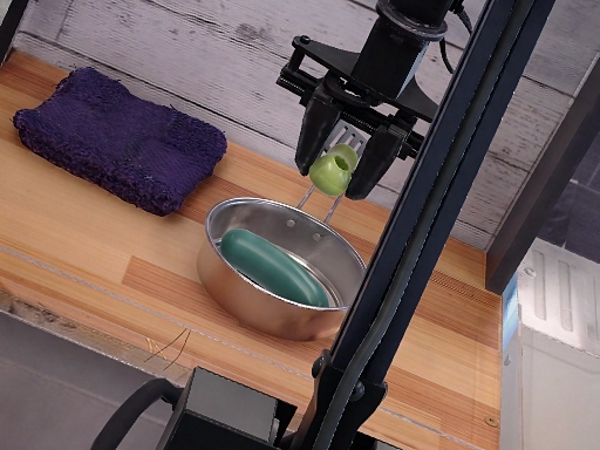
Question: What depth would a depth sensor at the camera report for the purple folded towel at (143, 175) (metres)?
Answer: 1.059

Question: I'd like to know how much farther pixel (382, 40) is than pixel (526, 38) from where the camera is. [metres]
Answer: 0.328

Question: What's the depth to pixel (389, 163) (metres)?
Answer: 1.011

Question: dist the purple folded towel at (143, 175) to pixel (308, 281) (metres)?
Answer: 0.117

